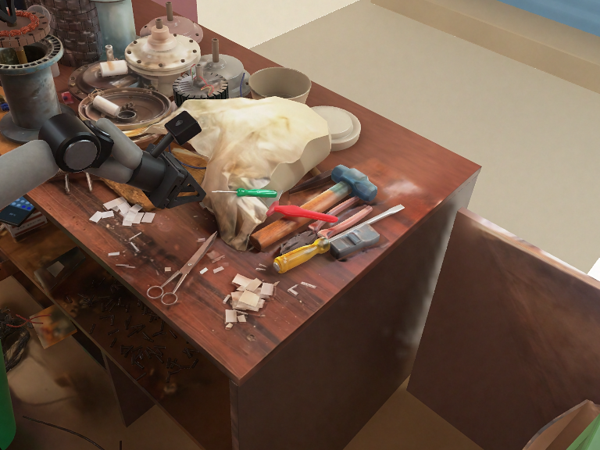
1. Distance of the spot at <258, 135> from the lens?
about 1102 millimeters
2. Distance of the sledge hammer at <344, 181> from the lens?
about 1157 millimeters
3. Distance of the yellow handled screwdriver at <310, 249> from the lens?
about 1027 millimeters
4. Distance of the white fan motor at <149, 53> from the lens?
about 1338 millimeters
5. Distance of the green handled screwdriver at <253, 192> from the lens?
about 1074 millimeters
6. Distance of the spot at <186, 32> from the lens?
about 1496 millimeters
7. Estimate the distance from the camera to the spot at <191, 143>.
about 1155 millimeters
